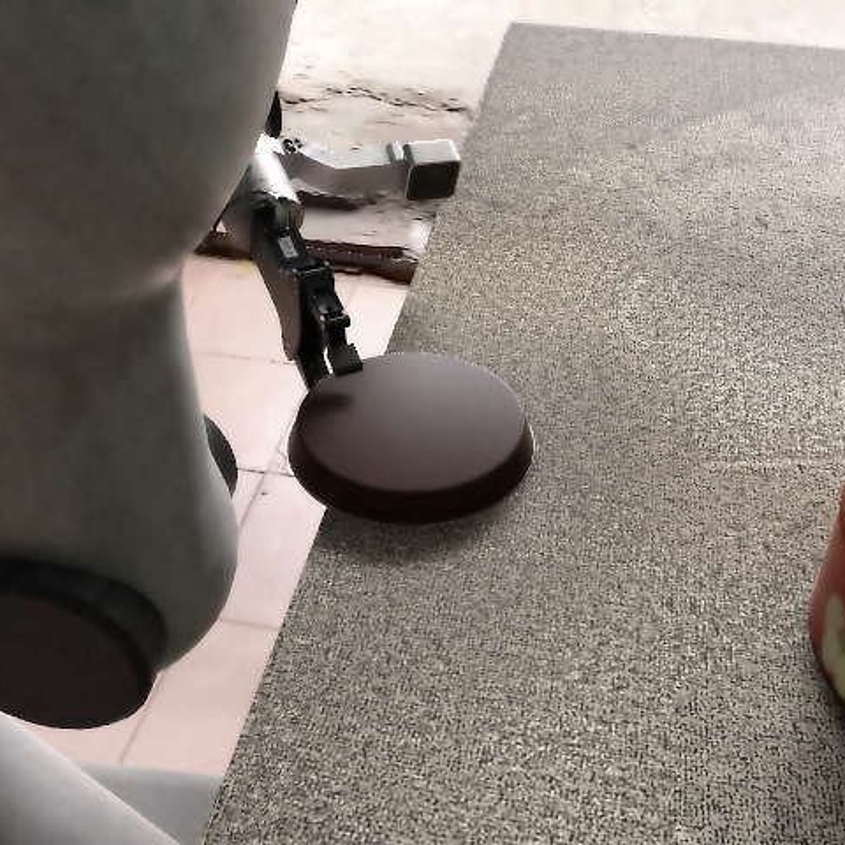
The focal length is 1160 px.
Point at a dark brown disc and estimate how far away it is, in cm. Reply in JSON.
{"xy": [393, 412], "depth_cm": 72.9}
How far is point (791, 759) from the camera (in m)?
0.559
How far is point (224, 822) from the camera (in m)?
0.526
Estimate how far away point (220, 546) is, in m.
0.563
